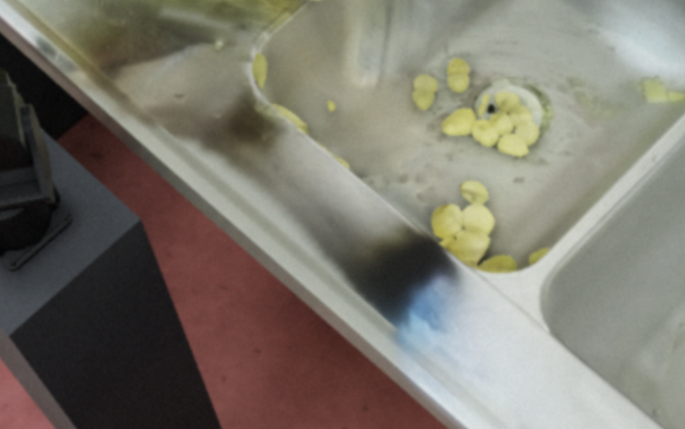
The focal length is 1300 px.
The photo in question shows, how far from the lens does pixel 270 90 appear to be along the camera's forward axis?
121.4cm

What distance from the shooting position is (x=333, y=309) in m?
1.03

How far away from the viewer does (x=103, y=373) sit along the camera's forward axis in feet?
3.99

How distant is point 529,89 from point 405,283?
1.159 ft

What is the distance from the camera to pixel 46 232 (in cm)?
106.1

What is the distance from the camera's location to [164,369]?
1327 millimetres

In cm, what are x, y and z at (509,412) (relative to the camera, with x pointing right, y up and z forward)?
(12.8, -15.2, 99.4)

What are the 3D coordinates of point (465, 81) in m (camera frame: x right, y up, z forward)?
(0.122, 0.132, 1.298)

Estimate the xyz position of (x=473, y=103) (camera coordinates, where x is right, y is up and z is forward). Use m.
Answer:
(0.131, 0.111, 1.306)

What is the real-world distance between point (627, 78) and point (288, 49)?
35.3 centimetres

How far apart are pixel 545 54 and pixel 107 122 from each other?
0.46 metres

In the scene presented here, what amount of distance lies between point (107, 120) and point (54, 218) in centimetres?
11.4

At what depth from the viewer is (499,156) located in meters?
1.28

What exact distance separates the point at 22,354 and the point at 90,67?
257 mm

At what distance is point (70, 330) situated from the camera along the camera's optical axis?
3.632 ft

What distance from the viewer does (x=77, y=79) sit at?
1.14 m

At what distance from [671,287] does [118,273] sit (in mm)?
504

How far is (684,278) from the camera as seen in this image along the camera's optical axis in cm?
120.4

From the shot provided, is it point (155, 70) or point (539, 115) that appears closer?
point (155, 70)
